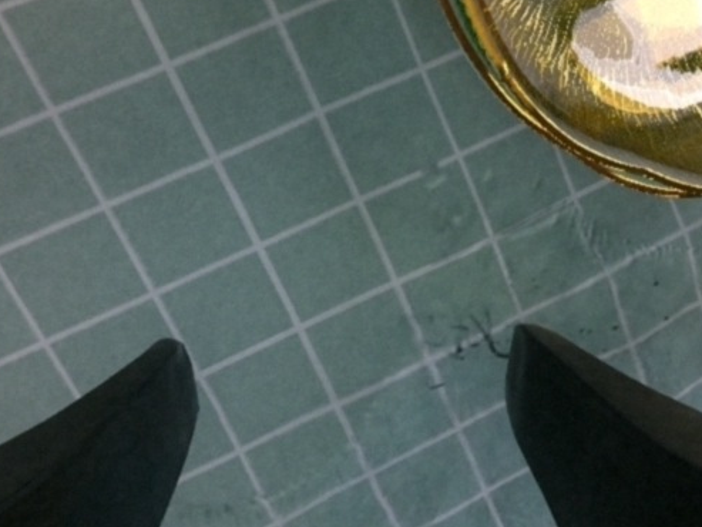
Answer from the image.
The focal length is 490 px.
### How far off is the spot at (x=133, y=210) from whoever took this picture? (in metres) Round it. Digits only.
0.20

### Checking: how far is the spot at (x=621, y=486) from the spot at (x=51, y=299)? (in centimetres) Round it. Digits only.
21

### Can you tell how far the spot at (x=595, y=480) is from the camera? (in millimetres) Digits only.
79

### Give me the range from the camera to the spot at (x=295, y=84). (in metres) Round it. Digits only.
0.20

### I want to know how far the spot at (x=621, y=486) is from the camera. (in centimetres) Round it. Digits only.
7

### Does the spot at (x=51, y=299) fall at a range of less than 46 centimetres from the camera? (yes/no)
Yes.

